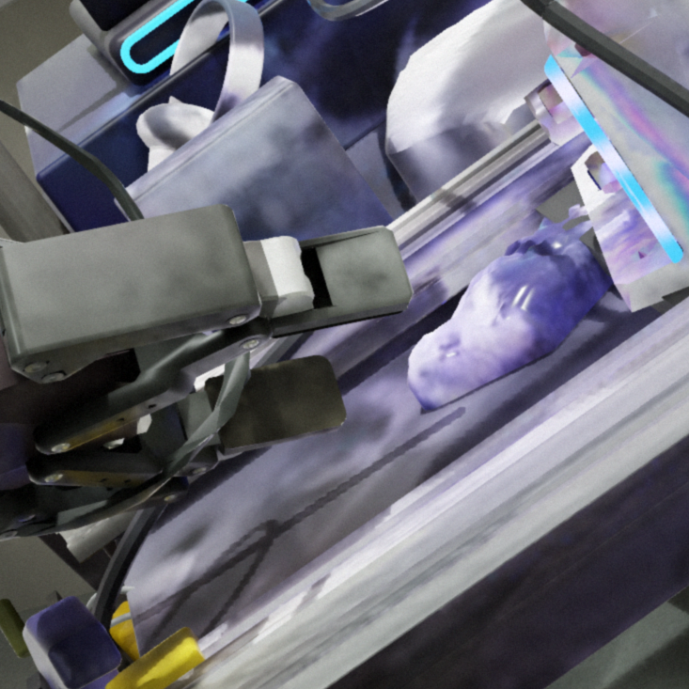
the crumpled plastic bag near 561,272/the spot at 155,60 closer to camera	crumpled plastic bag near 561,272
depth at the spot at 660,314 (millimeters)	712
the spot at 146,1 observed depth (millimeters)	1167
the spot at 169,420 or the spot at 608,679 in front	spot at 169,420
more remote of the spot at 202,508 and the spot at 665,571	spot at 202,508
the crumpled plastic bag near 561,272–the spot at 665,571 distance (millimeters)	170
direct distance the spot at 660,314–the spot at 146,1 (millimeters)	534
